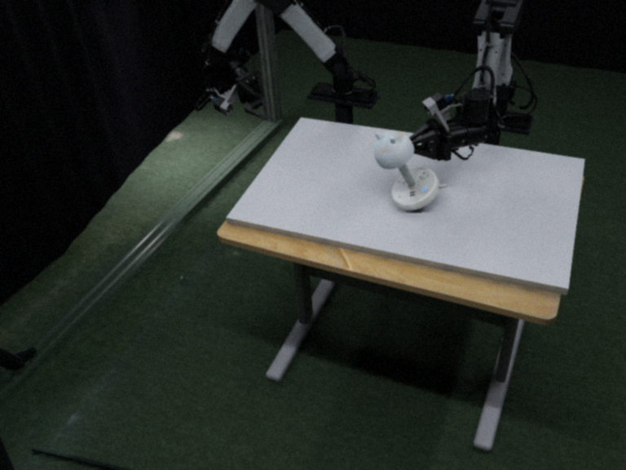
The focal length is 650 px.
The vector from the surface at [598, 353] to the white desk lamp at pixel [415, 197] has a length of 0.86 m.
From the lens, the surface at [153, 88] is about 2.87 m away.
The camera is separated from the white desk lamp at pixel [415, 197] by 1.55 m.
